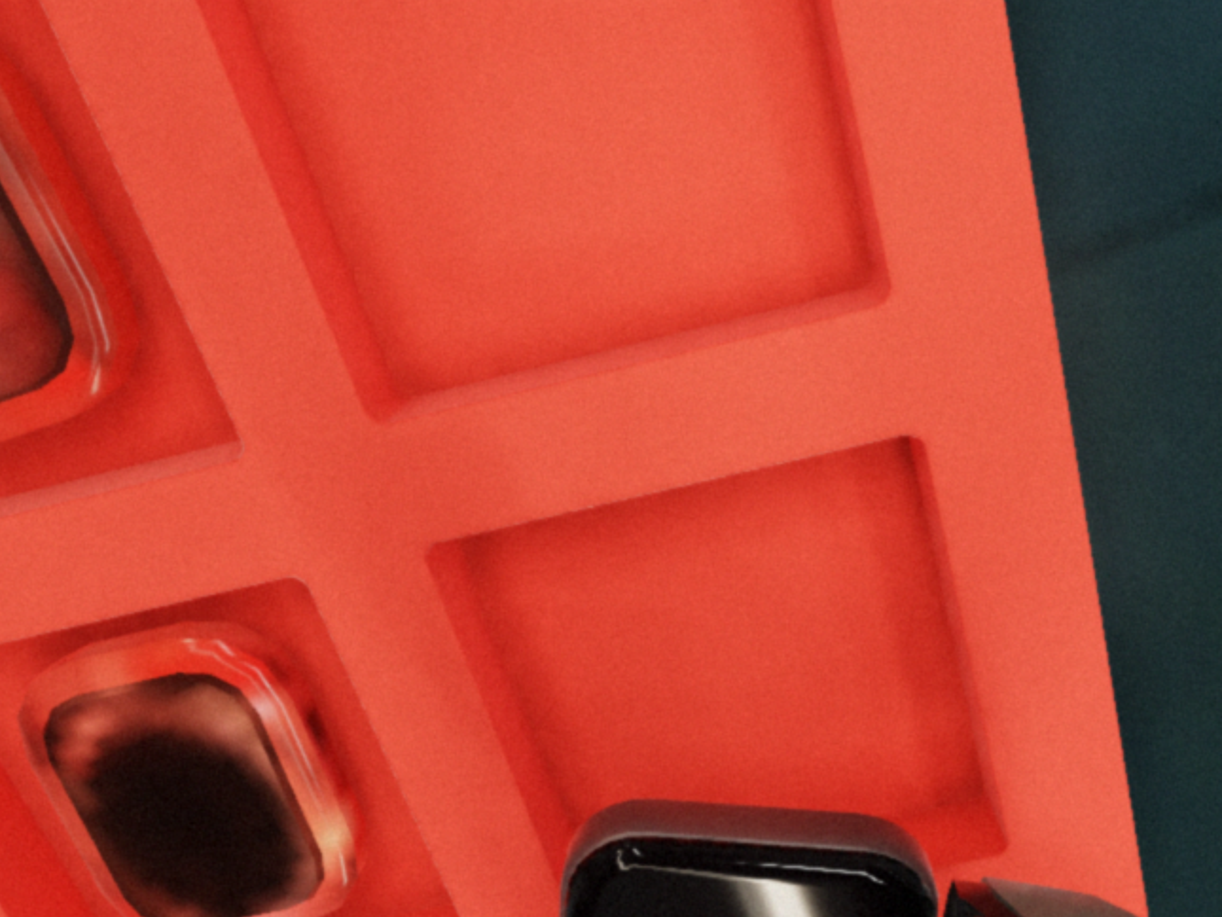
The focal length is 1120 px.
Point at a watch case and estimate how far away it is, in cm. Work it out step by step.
Location: (173, 741)
Edge pixels: (72, 837), (325, 729)
Size in pixels = sqrt((325 - 72)^2 + (837 - 729)^2) = 275 px
Real size ≈ 3.3 cm
Depth = focal length * real size / size in pixels = 1120 * 3.3 / 275 = 13.4 cm
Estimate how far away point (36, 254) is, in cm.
10.6
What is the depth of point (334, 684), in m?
0.134
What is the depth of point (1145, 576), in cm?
14.1
